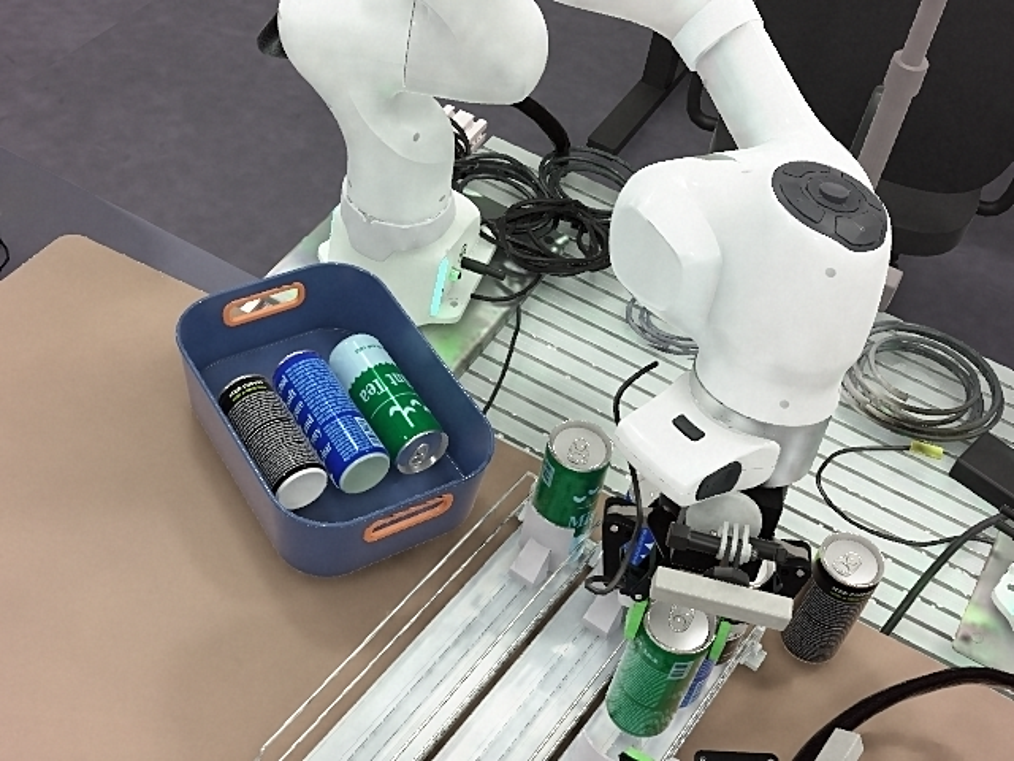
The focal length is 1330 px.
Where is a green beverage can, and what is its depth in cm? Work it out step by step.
Pixel: (566, 454)
Opposite edges: (539, 477), (600, 495)
Size in pixels = √((600 - 539)² + (495 - 477)²) = 64 px
True size ≈ 5.1 cm
Depth = focal length × true size / size in pixels = 1330 × 5.1 / 64 = 106.0 cm
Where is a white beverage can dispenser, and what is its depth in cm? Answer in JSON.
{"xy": [495, 595], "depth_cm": 110.4}
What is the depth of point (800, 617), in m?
1.082
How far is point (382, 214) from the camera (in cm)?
137.4
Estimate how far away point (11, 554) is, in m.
1.078
